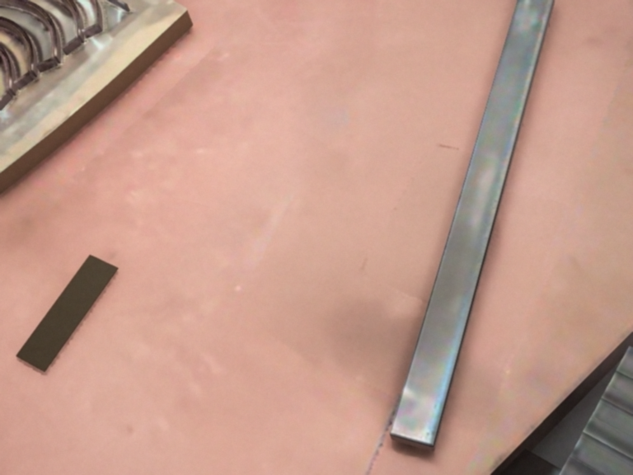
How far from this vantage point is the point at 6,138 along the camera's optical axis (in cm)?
46.8

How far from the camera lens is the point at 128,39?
1.614 ft

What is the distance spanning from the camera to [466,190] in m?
0.41

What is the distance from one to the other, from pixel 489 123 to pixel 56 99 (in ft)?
0.79

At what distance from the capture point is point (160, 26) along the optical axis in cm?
49.3

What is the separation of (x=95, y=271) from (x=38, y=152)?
85mm

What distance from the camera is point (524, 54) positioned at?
447 millimetres

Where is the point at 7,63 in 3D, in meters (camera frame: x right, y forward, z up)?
(-0.179, 0.490, 0.101)

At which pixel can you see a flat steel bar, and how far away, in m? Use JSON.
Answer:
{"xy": [472, 232], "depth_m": 0.399}

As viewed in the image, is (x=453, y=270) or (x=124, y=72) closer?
(x=453, y=270)

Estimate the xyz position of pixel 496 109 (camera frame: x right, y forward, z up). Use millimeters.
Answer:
(92, 432, 65)

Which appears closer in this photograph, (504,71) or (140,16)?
(504,71)

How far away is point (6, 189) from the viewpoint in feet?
1.53

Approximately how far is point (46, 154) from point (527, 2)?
0.28 meters

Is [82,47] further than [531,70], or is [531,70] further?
[82,47]

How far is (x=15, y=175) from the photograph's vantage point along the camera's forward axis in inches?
18.31

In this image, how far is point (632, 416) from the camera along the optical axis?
0.960 ft

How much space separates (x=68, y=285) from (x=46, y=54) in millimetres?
152
